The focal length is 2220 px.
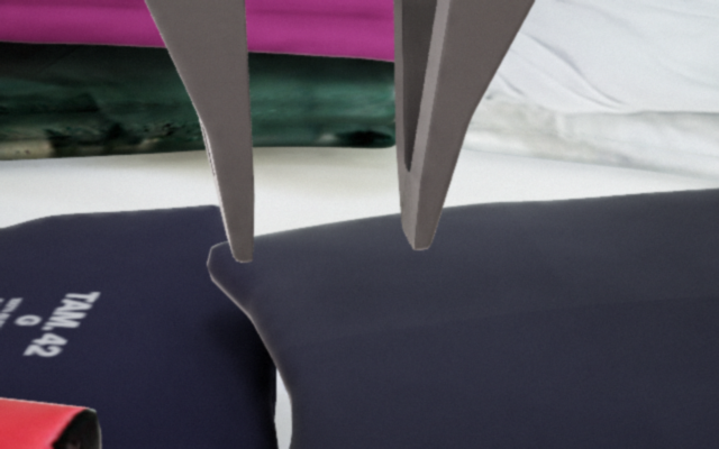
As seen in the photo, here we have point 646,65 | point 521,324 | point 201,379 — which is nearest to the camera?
point 521,324

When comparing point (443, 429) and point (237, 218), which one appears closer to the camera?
point (237, 218)

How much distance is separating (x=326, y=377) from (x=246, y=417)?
0.055 metres

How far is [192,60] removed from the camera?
398 millimetres

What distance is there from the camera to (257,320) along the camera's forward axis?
0.659m

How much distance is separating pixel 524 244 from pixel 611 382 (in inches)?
4.13

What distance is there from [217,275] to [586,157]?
0.280 metres

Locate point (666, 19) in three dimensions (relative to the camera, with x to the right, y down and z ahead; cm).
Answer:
(13.4, -8.9, 96.6)

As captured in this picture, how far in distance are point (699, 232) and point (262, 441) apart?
0.158 metres

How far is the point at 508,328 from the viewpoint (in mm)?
625

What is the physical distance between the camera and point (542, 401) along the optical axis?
58.2 centimetres

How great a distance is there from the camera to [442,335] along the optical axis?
2.046 ft

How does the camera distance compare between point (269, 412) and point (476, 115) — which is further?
point (476, 115)

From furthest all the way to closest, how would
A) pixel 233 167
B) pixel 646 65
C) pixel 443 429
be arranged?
pixel 646 65, pixel 443 429, pixel 233 167

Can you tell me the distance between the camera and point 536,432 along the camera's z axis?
56.6 cm

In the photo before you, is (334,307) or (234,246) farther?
(334,307)

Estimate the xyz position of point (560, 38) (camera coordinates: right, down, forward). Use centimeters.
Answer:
(8.7, -8.1, 96.2)

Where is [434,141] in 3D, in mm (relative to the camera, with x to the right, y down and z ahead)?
(14, -16, 420)

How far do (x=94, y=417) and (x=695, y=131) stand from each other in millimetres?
428

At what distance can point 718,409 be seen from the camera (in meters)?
0.575

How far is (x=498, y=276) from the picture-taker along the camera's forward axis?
0.662 m

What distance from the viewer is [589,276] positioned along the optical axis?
659 millimetres

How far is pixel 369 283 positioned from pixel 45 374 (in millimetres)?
103
